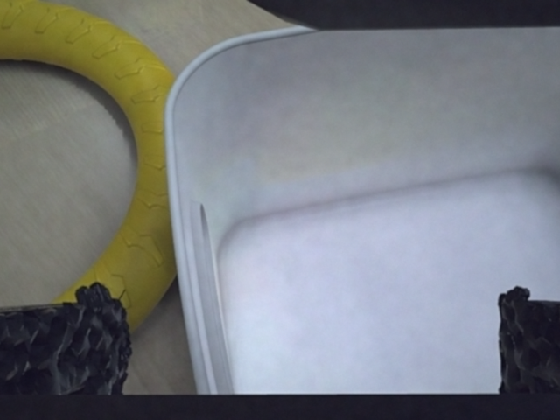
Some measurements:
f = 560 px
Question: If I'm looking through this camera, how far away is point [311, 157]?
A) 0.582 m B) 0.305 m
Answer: B

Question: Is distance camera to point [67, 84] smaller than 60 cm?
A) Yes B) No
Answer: A

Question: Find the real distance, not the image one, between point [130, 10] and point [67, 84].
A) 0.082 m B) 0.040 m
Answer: A

